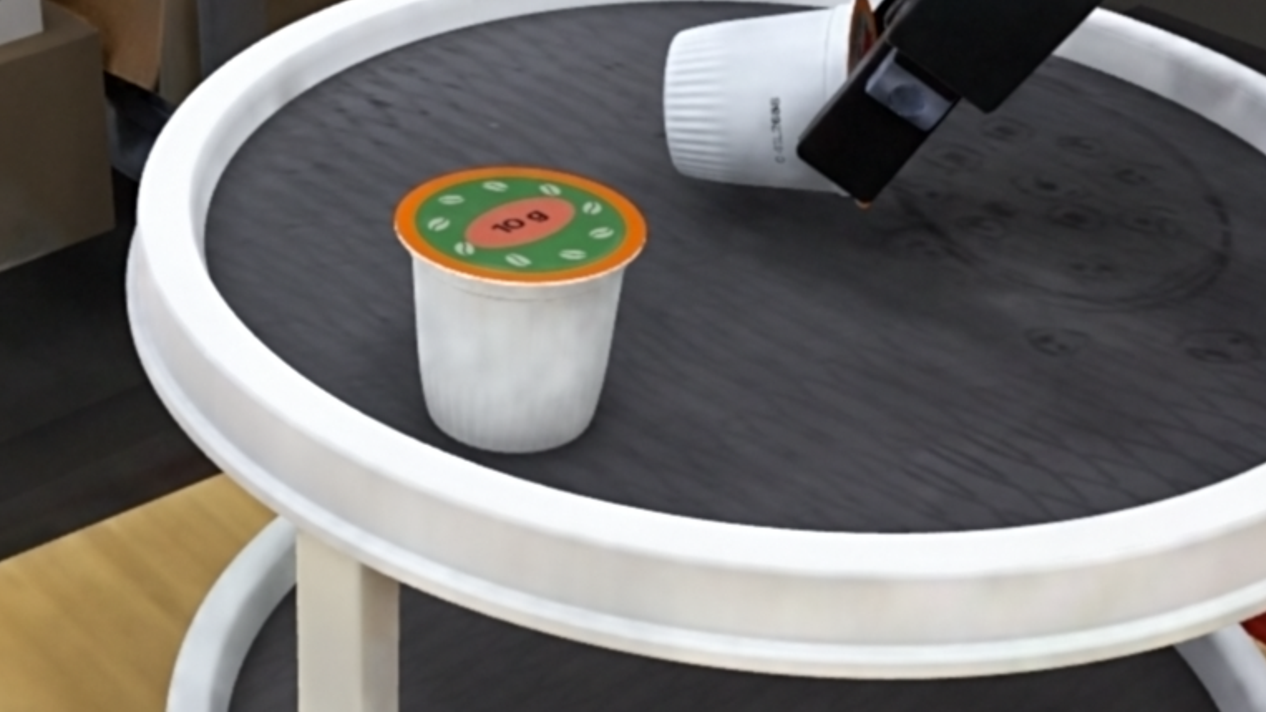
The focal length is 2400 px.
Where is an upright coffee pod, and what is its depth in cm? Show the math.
Position in the image: (496, 264)
Edges: (520, 169), (520, 453)
Size in pixels = 453 − 169 = 284 px
Real size ≈ 5.9 cm
Distance from the camera = focal length × real size ÷ size in pixels = 2400 × 5.9 ÷ 284 = 49.9 cm
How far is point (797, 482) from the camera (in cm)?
48.0
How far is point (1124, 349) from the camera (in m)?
0.528
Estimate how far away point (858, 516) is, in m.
0.469
